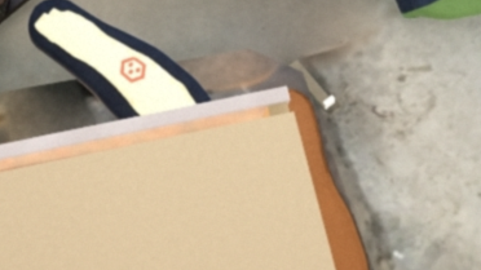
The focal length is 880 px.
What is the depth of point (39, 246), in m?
0.480
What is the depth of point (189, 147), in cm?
50.1
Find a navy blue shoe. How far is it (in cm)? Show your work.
Location: (140, 69)
Endpoints: (91, 91), (136, 37)
Apparent size = sqrt((136 - 91)^2 + (91 - 37)^2) = 70 px
Real size ≈ 7.7 cm
Distance = focal length * real size / apparent size = 880 * 7.7 / 70 = 96.8 cm
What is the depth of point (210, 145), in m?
0.501
